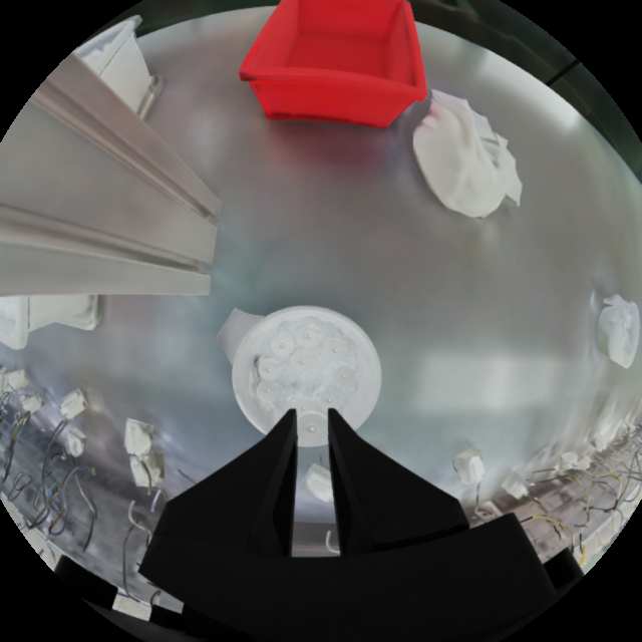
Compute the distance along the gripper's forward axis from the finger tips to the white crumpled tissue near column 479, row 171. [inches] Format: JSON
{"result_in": 3}
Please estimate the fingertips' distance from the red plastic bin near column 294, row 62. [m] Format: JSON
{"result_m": 0.33}
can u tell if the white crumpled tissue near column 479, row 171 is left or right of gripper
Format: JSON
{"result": "right"}
